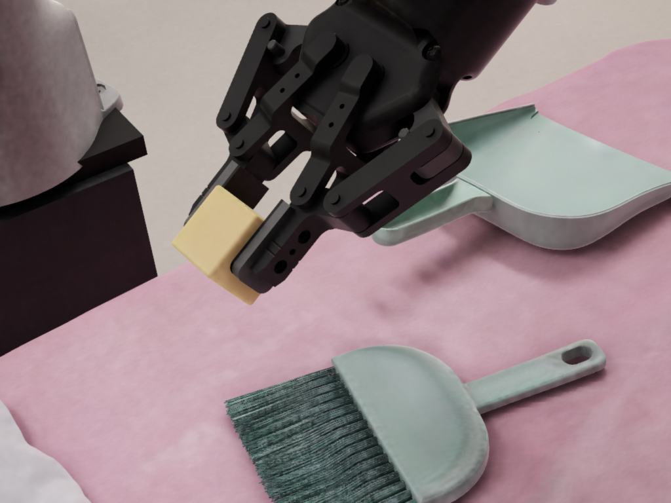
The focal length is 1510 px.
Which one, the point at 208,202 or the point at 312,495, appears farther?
the point at 312,495

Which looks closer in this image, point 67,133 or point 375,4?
point 375,4

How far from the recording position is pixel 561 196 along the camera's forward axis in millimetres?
924

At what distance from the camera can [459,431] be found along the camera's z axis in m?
0.760

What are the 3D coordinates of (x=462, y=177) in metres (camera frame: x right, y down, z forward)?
(0.075, -0.044, 0.893)

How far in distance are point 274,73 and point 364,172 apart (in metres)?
0.094

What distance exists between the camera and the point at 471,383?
79.2 cm

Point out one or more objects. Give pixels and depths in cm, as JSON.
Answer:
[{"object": "green brush", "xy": [328, 449], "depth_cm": 76.6}, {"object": "yellow block", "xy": [229, 228], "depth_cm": 63.4}]

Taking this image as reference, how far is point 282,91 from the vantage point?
652mm

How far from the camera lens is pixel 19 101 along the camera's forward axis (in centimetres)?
95.1

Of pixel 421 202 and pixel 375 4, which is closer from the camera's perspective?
pixel 375 4

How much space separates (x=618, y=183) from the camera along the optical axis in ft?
3.045

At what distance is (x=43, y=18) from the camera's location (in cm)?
96.0

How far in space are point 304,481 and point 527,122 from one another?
0.343 metres

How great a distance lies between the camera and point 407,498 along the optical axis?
0.738 meters

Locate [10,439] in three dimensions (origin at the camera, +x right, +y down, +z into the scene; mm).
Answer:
(-170, 99, 793)

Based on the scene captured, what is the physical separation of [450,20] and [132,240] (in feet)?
1.534

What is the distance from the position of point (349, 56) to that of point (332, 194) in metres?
0.068
